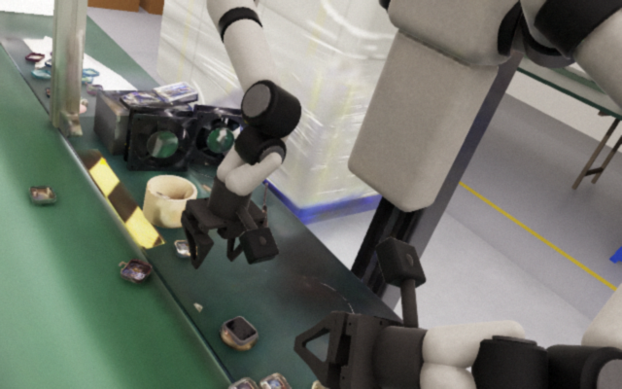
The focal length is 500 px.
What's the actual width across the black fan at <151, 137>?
It measures about 0.130 m.
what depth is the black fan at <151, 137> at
I'd say 0.985 m.
